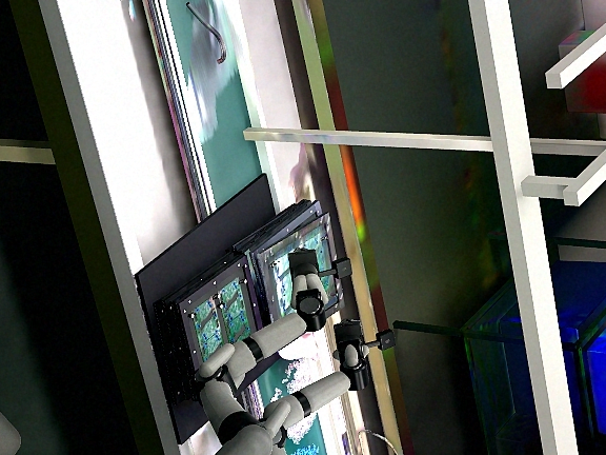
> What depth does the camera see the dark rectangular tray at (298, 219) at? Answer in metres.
3.80 meters
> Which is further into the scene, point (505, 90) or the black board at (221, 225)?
the black board at (221, 225)
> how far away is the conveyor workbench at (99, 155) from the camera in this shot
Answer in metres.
3.39 meters
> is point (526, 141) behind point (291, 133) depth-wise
no
